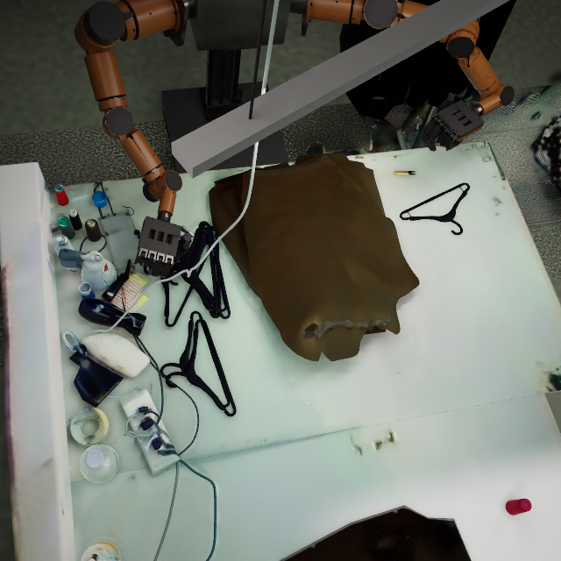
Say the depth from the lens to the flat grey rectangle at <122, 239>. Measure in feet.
7.4
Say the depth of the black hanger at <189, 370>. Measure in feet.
6.8
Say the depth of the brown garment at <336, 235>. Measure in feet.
7.4
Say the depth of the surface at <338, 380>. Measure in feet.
7.0
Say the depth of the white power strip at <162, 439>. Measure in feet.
6.4
